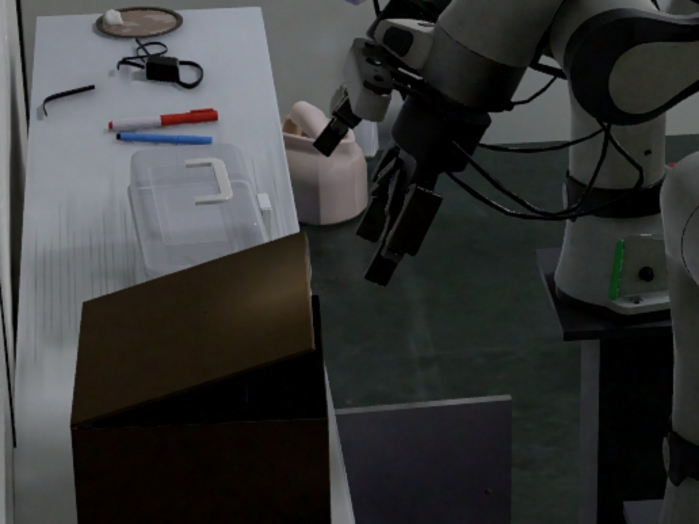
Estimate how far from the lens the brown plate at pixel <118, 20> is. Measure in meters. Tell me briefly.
About 4.00 metres from the camera.
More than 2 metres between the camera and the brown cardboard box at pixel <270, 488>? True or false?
true
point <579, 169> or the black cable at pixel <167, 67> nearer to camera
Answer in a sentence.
Point <579, 169> is closer to the camera.
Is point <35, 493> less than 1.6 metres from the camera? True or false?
false
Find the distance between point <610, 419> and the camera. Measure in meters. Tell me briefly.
Maybe 3.17 metres.
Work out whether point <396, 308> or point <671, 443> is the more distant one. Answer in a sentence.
That would be point <396, 308>.
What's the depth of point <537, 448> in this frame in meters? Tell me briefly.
Maybe 3.78 metres.
